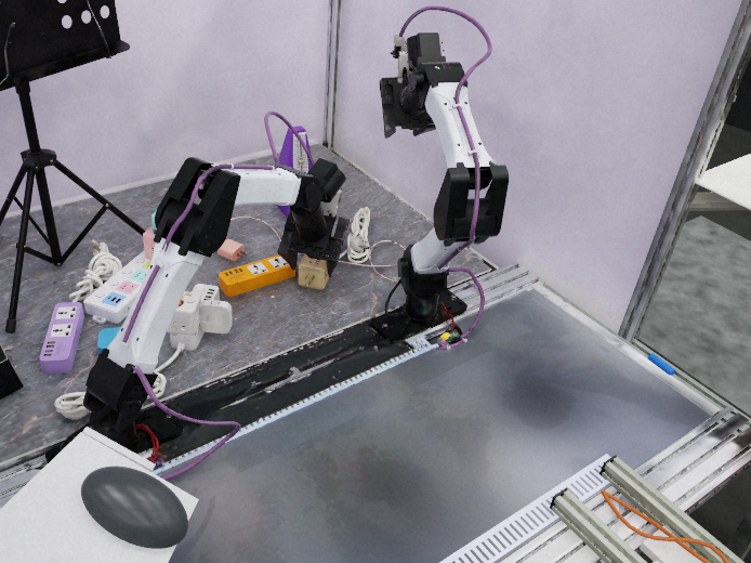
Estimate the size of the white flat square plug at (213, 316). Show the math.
Actual size ~ 6.0 cm
Opposite edges: (199, 316), (231, 316)
Size in pixels = 231 - 199 = 32 px
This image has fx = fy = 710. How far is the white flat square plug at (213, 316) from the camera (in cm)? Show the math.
Distance from the camera = focal length * actual size / size in pixels = 710 * 6.0 / 32 = 133.1 cm
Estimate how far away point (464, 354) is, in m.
1.331
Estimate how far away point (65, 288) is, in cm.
143.0
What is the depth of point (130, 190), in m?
1.762
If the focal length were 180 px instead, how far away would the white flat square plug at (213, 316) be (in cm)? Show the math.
Distance from the camera = focal length * actual size / size in pixels = 180 * 6.0 / 32 = 33.8 cm
